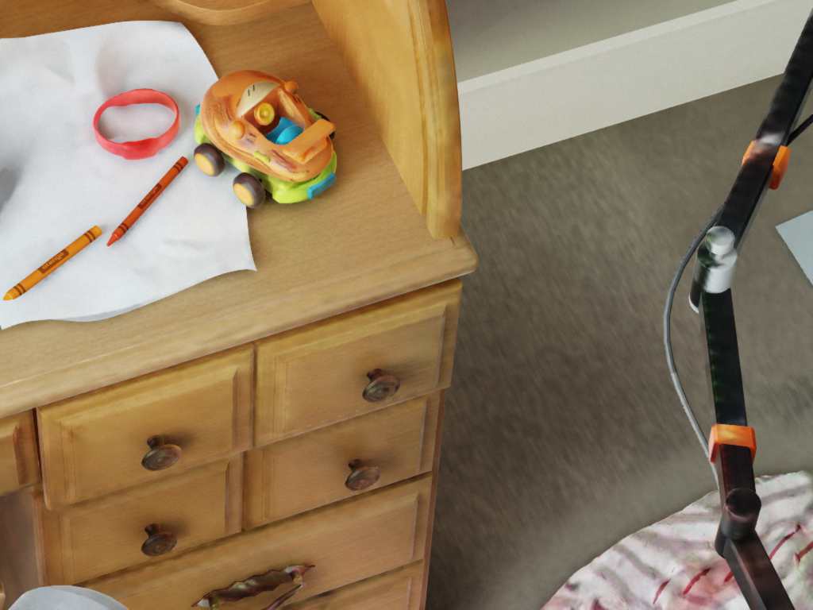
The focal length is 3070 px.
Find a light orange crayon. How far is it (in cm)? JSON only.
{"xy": [21, 287], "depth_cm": 235.3}
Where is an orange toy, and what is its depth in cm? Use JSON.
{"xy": [235, 131], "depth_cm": 238.7}
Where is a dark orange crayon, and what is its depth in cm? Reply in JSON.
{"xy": [122, 226], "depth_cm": 239.0}
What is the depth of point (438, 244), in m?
2.407
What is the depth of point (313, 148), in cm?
238.8
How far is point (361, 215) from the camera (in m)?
2.419
